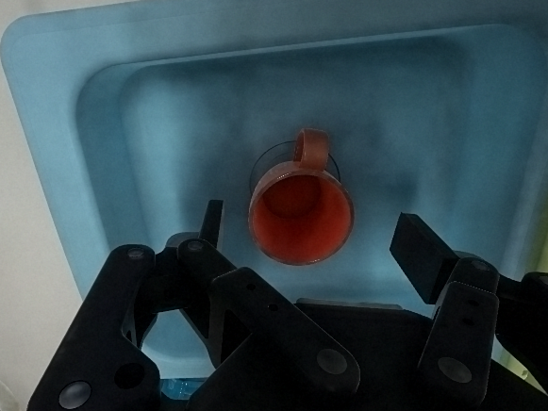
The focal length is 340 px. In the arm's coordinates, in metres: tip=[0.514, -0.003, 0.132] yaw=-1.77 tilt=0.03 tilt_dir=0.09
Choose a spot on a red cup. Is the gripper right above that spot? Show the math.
Red cup: at (303, 205)
Going straight down, the gripper lands at: (292, 175)
Gap right in the image ≈ 0.009 m
Gap up in the image ≈ -0.021 m
Image right, in the arm's axes = (cos(yaw), sin(yaw)) = (cos(-1.77), sin(-1.77)) = (-0.198, -0.980)
Image up, in the arm's axes = (-sin(yaw), cos(yaw)) = (0.980, -0.198)
Move = gap right × image right + gap up × image up = 0.009 × (-0.198, -0.980) + (-0.021) × (0.980, -0.198) = (-0.022, -0.005) m
New position = tip + move = (0.514, -0.003) + (-0.022, -0.005) = (0.492, -0.008) m
Distance to move = √((-0.022)² + (-0.005)²) = 0.023 m
Lined up (within 0.02 m)? 0.023 ≥ 0.02, so no
